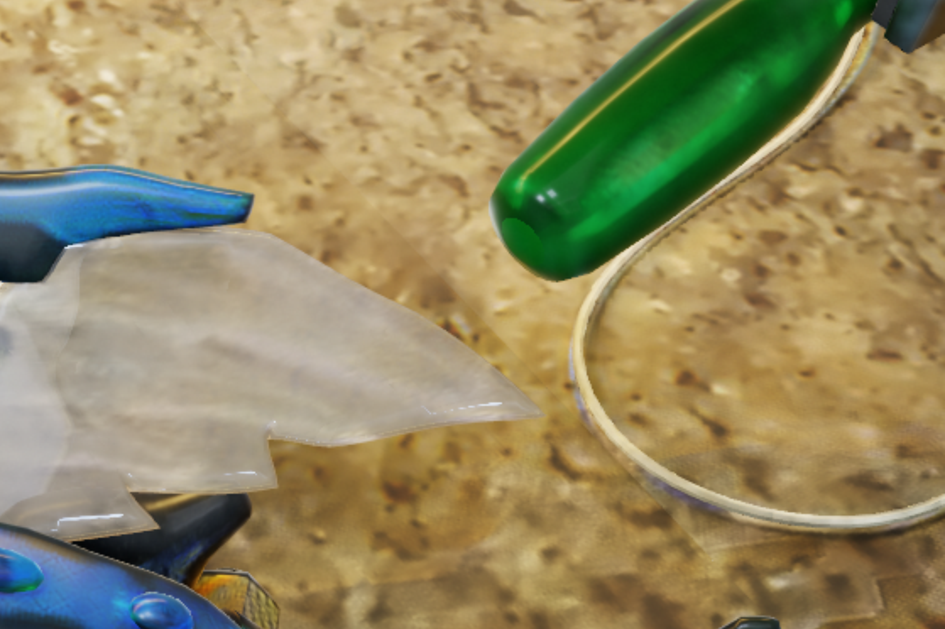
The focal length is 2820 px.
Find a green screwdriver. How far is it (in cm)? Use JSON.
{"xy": [660, 95], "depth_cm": 39.6}
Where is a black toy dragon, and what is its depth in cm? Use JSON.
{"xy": [63, 391], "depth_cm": 46.2}
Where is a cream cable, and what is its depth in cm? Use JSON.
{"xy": [638, 455], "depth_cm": 58.4}
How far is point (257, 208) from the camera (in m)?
0.670
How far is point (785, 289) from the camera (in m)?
0.633
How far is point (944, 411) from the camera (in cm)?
59.7
